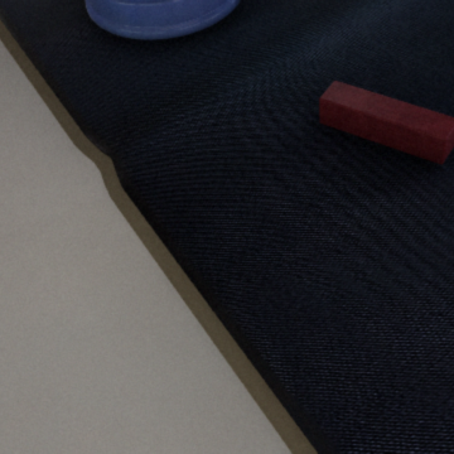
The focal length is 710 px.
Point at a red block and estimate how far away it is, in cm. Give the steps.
Location: (409, 122)
Edges: (379, 143), (394, 99)
Size in pixels = sqrt((394 - 379)^2 + (143 - 99)^2) = 46 px
Physical size ≈ 1.5 cm
Distance from the camera = focal length * physical size / size in pixels = 710 * 1.5 / 46 = 23.2 cm
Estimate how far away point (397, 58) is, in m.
0.263
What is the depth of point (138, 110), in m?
0.257
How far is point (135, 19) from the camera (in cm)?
27.6
